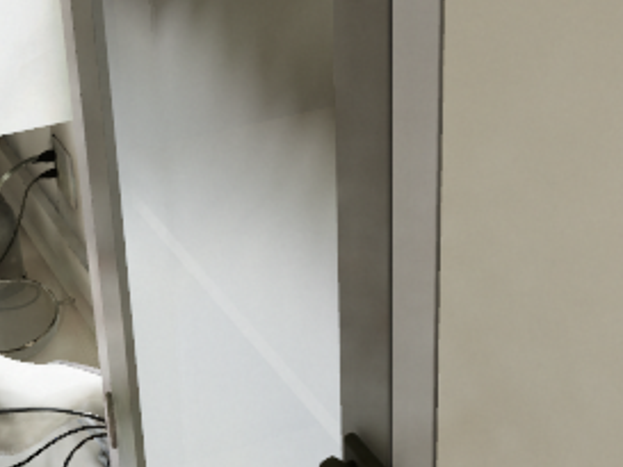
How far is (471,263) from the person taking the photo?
25.71 inches

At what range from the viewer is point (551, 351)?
60.8 centimetres

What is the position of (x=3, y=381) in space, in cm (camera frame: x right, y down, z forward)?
(-34.3, 16.5, 158.6)

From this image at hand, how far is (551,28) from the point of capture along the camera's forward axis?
0.551 meters

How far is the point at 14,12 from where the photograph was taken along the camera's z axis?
2242mm

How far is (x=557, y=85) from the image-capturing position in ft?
1.826

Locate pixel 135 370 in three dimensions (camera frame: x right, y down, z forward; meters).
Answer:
(-0.157, 0.122, 1.278)

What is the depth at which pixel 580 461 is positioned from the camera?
60.7 centimetres

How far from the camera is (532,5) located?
1.834 ft

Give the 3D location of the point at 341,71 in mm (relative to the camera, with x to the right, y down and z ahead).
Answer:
(15, -82, 728)

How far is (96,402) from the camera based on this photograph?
1.669 metres

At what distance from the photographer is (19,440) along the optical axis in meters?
1.593
